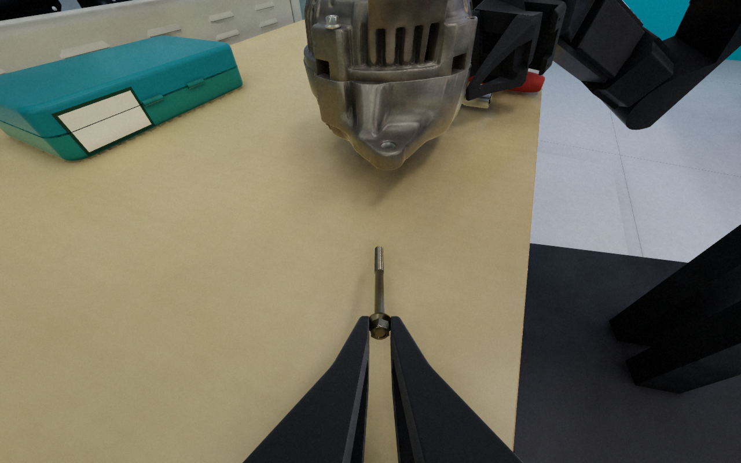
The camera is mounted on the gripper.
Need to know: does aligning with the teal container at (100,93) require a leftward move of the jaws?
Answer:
yes
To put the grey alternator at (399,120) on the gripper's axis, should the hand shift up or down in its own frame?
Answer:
In the tool frame, pointing straight at the grey alternator at (399,120) requires the gripper to move up.
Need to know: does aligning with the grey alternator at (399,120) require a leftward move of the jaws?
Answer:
no
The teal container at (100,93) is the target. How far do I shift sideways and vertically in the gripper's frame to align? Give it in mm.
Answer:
It's 287 millimeters to the left and 86 millimeters up in the gripper's frame.
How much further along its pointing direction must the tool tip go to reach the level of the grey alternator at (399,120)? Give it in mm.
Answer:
134 millimeters.
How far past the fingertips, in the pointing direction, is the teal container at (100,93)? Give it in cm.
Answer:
23.0 centimeters in the pointing direction.
